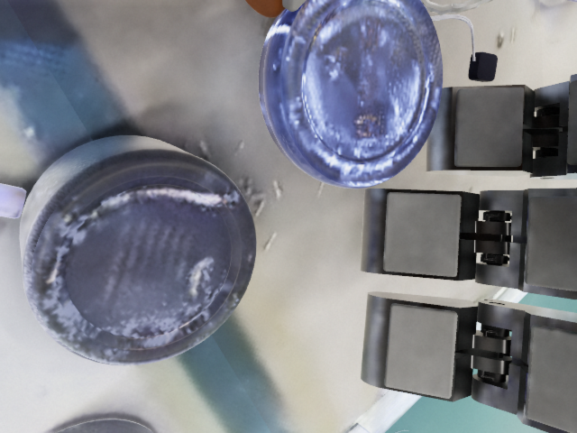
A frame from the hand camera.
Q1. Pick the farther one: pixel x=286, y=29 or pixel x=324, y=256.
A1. Pixel x=324, y=256.

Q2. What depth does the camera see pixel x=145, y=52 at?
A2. Roughly 13.6 cm.

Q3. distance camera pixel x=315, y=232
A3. Roughly 19.3 cm.

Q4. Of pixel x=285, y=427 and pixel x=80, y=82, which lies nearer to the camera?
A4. Pixel x=80, y=82.

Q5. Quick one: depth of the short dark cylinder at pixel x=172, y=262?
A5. Roughly 12.5 cm.

